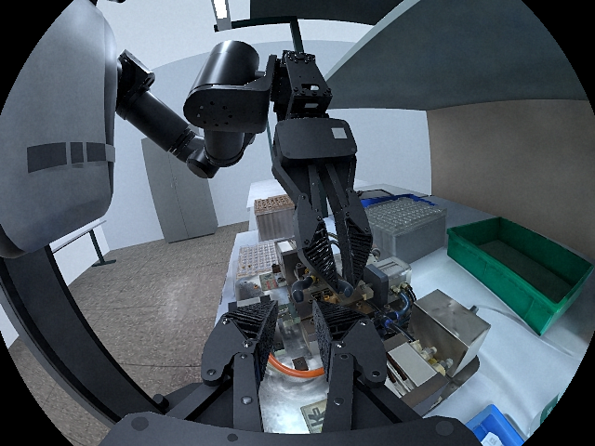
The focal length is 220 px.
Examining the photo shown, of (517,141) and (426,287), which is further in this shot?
(517,141)

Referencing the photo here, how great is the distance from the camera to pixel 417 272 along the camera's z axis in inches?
18.68

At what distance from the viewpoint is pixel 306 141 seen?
197 millimetres

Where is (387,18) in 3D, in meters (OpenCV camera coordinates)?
(0.127, -0.291, 0.192)

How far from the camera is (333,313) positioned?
12.0 cm

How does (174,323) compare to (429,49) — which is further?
(174,323)

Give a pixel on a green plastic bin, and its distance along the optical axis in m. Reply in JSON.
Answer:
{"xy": [536, 268], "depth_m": 0.310}

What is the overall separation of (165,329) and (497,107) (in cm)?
236.1

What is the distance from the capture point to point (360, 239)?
20.1cm

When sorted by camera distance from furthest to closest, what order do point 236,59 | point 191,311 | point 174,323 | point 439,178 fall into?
1. point 191,311
2. point 174,323
3. point 439,178
4. point 236,59

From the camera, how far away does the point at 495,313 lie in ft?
0.898

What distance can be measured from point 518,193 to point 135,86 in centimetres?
125.0

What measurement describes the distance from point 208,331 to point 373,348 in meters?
1.557

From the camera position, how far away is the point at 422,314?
232 mm

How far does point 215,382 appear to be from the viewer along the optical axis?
6.0 cm

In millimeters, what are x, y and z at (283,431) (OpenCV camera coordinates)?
(-16, 229, 161)

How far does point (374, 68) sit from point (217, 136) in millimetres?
375

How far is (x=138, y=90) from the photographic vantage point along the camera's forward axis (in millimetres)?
312
